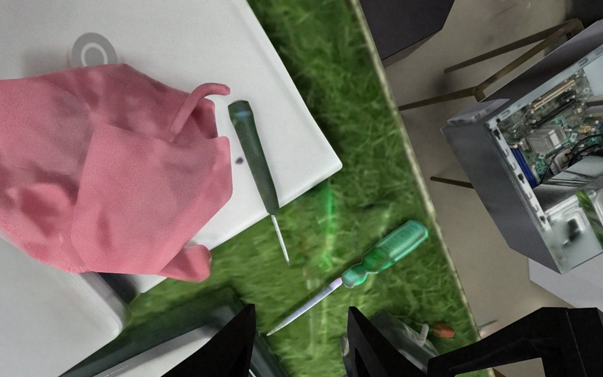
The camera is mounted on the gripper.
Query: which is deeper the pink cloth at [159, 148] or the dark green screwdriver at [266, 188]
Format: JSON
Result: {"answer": "dark green screwdriver"}
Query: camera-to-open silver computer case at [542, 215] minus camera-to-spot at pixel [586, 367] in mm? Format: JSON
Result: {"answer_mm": 335}
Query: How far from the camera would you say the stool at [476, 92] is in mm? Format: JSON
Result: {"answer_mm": 490}
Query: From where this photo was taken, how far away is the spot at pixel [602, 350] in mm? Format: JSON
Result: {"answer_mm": 86}
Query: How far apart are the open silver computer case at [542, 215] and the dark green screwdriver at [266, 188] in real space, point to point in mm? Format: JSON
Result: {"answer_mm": 544}
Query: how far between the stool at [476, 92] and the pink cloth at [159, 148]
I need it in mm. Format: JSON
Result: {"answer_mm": 618}
